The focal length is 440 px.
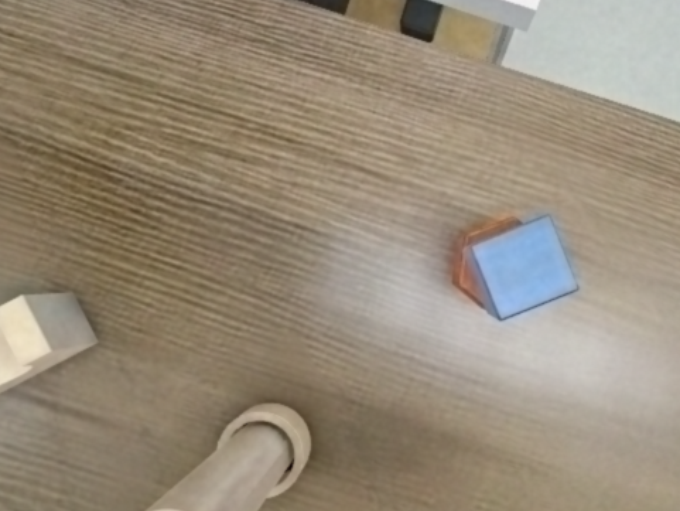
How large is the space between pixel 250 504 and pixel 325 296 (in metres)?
0.10

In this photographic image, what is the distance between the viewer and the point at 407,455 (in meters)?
0.21

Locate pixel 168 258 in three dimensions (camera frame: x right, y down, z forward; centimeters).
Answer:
(-8.0, 0.3, 24.3)

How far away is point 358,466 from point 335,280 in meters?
0.09

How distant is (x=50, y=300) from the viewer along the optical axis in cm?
23.6

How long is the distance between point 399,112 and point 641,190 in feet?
0.42

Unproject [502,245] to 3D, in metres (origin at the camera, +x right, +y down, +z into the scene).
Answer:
(0.059, -0.003, 0.145)

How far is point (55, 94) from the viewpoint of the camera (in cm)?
25.9

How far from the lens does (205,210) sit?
24.1 centimetres

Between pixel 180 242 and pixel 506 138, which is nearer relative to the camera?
pixel 506 138

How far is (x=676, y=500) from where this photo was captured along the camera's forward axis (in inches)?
7.30

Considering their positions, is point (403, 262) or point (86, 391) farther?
point (86, 391)

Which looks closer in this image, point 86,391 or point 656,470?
point 656,470

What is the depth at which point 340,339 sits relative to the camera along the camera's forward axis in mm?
224

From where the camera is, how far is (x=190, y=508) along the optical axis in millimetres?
144

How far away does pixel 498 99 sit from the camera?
21.4 cm

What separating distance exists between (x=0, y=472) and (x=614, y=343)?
1.042 ft
